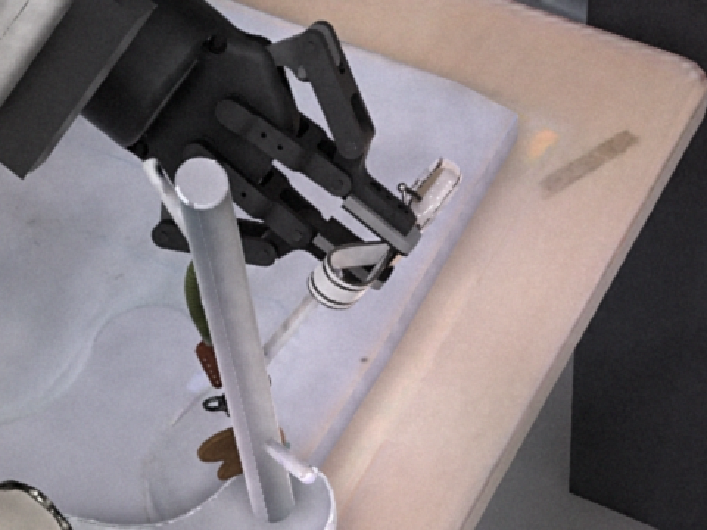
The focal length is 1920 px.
| sensor-to-white car key fob near (324, 289) distance | 80.5 centimeters. |
| the white key stand near (302, 488) camera depth | 93.3 centimeters. |
| the point at (355, 240) distance from lens | 87.7 centimeters. |
| proximity winner the point at (285, 41) vs the point at (620, 386) | The point at (285, 41). |
| the point at (150, 125) vs the point at (373, 301) farther | The point at (373, 301). |
| Distance (the white key stand near (302, 488), the point at (150, 125)) | 19.7 centimeters. |
